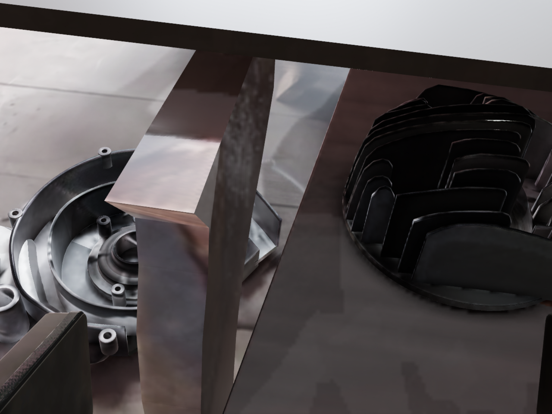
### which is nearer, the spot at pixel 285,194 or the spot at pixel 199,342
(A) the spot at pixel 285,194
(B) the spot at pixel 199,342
(B)

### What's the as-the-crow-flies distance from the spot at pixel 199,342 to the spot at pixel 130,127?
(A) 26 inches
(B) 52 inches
(A)

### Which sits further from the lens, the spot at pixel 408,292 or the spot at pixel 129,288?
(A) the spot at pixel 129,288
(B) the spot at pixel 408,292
(A)

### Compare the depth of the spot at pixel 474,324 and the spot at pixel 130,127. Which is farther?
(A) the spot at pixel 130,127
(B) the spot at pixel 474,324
(A)

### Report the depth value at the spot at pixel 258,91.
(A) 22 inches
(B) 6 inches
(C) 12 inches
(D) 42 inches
(C)

